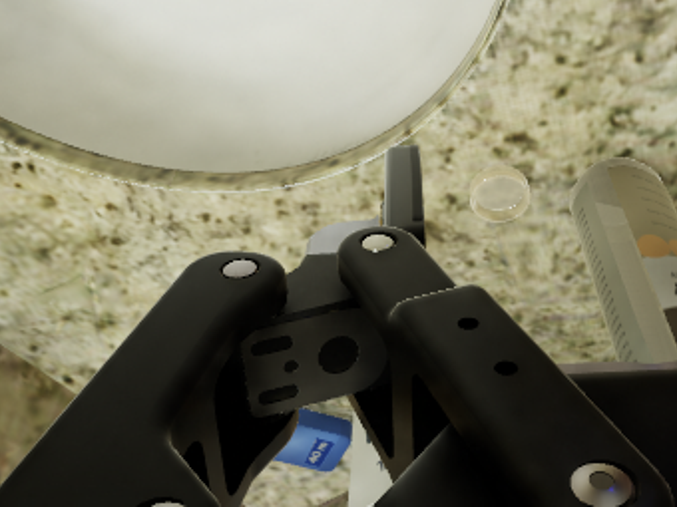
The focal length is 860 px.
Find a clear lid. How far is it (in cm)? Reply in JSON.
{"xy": [488, 197], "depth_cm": 48.5}
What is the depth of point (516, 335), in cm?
9.5
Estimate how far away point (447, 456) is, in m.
0.087
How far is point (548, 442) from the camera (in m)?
0.079
